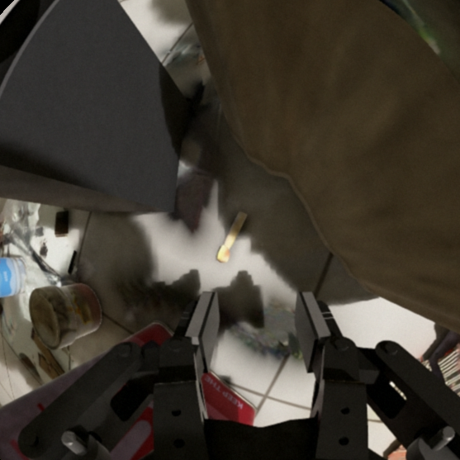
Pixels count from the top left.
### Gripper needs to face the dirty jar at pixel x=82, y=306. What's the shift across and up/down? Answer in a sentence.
I'd say 0.214 m to the left and 0.080 m down.

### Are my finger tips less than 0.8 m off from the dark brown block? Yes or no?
Yes.

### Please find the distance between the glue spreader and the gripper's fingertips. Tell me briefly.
Approximately 0.124 m.

